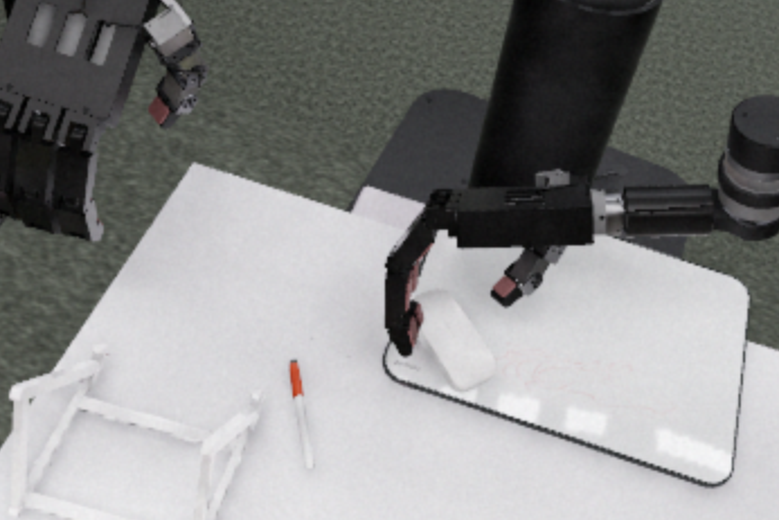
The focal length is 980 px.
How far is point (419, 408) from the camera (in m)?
1.046
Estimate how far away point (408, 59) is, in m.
2.441
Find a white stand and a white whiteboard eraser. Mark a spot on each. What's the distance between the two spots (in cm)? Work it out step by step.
White stand: pixel (88, 516), depth: about 90.2 cm
White whiteboard eraser: pixel (446, 332), depth: about 107.2 cm
Difference in the image plane: about 35.6 cm
Depth difference = 107.2 - 90.2 = 17.0 cm
Distance = sqrt(difference in the image plane^2 + depth difference^2) = sqrt(35.6^2 + 17.0^2) = 39.5 cm
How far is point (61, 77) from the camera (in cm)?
85.3
